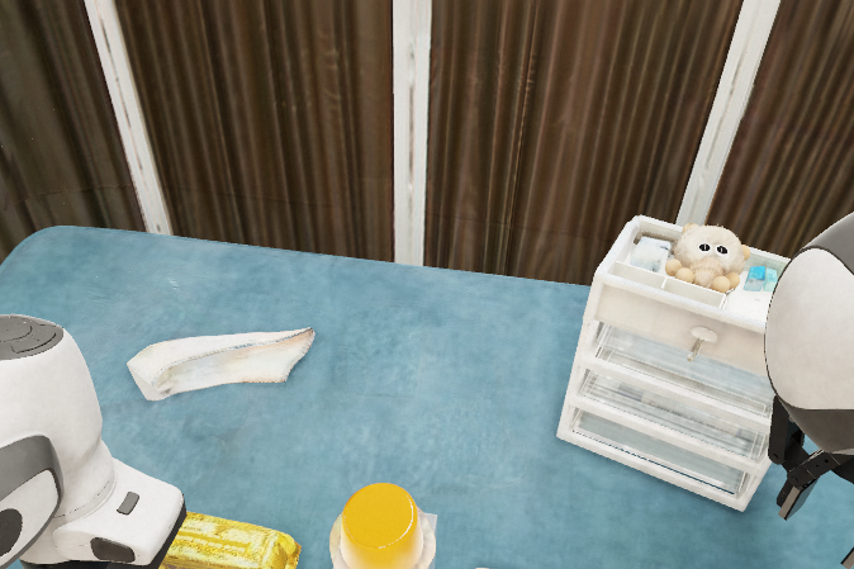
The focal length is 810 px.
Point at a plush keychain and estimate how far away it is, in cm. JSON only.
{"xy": [712, 246], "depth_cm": 79.5}
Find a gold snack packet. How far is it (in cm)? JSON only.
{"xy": [203, 544], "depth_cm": 77.9}
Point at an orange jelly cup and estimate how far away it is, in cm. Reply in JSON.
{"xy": [397, 534], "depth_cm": 65.6}
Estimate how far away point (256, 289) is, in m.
1.106
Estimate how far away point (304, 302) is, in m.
1.089
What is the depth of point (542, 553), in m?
0.835
